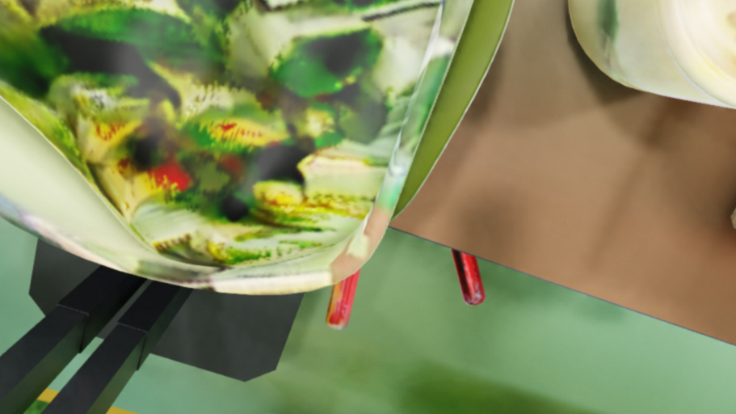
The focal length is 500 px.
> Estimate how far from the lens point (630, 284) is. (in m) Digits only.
0.229
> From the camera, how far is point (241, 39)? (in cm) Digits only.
12.8
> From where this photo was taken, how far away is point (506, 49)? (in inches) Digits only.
7.7
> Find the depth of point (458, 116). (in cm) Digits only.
12.8
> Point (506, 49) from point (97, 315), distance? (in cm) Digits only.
84.0
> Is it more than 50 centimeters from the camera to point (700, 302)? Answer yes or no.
no
